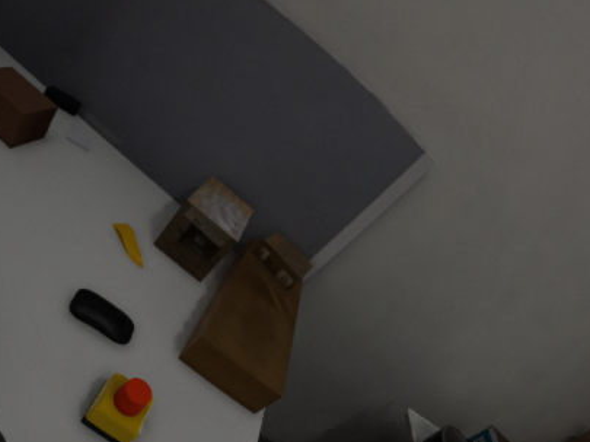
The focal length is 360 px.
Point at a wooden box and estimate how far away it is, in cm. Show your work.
Position in the image: (198, 235)
Edge pixels: (180, 208), (230, 249)
Size in pixels = sqrt((230 - 180)^2 + (249 - 208)^2) = 65 px
Actual size: about 13.4 cm
Depth = focal length * actual size / size in pixels = 360 * 13.4 / 65 = 74.2 cm
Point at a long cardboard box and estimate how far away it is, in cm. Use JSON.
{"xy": [233, 353], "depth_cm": 58.4}
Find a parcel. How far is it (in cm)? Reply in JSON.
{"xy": [13, 110], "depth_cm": 55.1}
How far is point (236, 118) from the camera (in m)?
0.822
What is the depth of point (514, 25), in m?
0.612
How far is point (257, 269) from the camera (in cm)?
83.6
